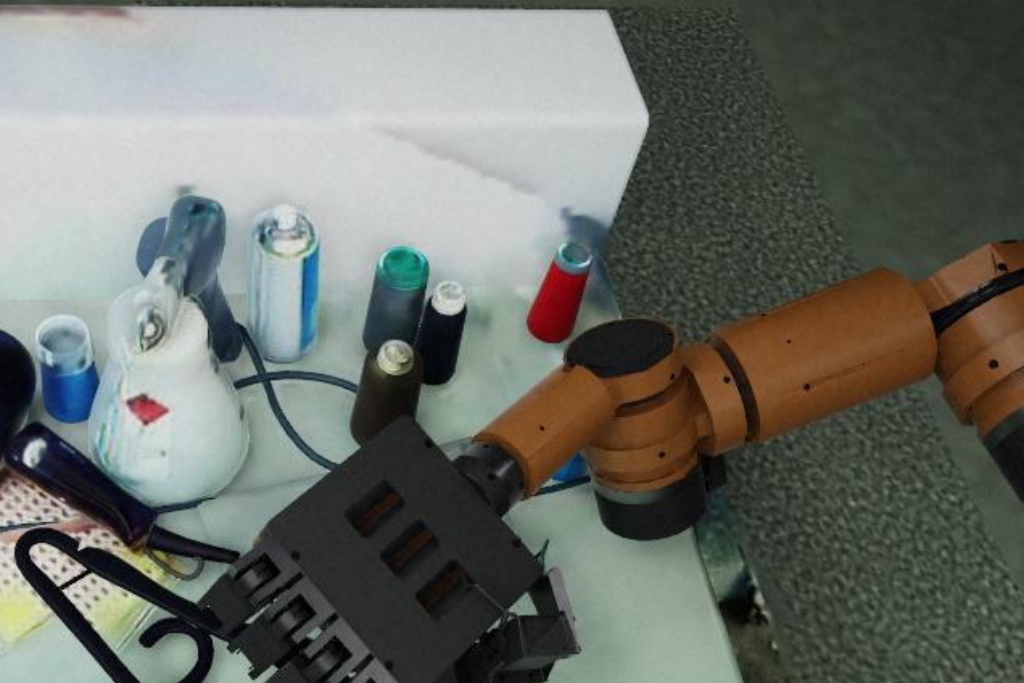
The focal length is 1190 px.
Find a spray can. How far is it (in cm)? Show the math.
Position in the image: (277, 297)
Opposite edges: (248, 283), (318, 285)
Apparent span = sqrt((318 - 248)^2 + (285 - 283)^2) = 70 px
True span: about 5.5 cm
Depth = focal length * true span / apparent span = 1190 * 5.5 / 70 = 93.5 cm
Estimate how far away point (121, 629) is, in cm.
82.5
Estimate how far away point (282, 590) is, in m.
0.696
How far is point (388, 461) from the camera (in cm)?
68.9
